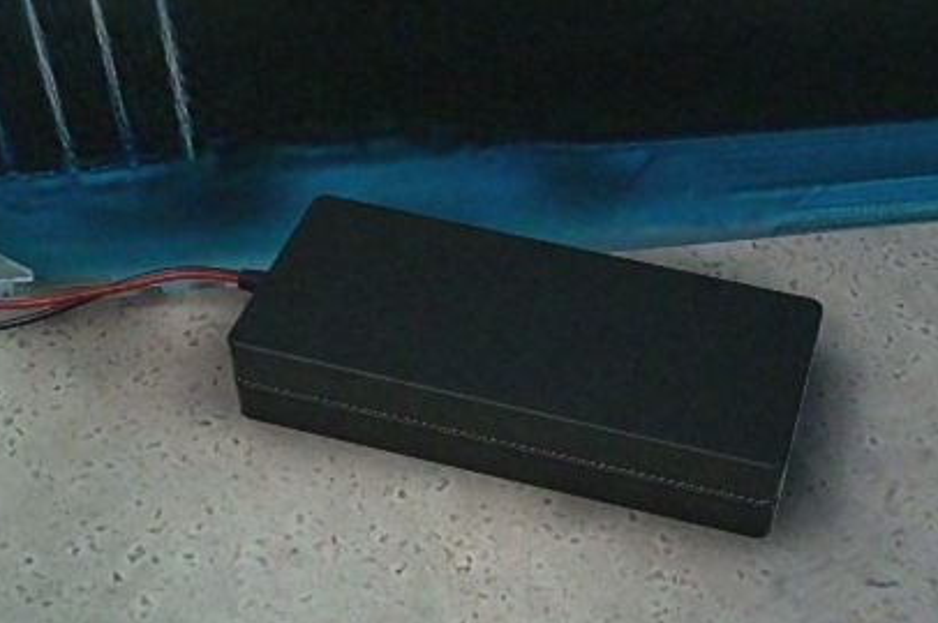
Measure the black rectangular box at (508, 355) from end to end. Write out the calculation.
True size ~ 14.2 cm
Edge pixels: (252, 296), (796, 421)
Apparent size = sqrt((796 - 252)**2 + (421 - 296)**2) = 558 px
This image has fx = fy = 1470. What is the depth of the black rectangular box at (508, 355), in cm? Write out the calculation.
Depth = focal length * true size / apparent size = 1470 * 14.2 / 558 = 37.4 cm
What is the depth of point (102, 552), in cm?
35.6
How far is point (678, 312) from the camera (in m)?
0.381
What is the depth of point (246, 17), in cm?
43.6
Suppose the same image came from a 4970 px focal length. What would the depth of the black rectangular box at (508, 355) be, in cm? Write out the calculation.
Depth = focal length * true size / apparent size = 4970 * 14.2 / 558 = 126.5 cm
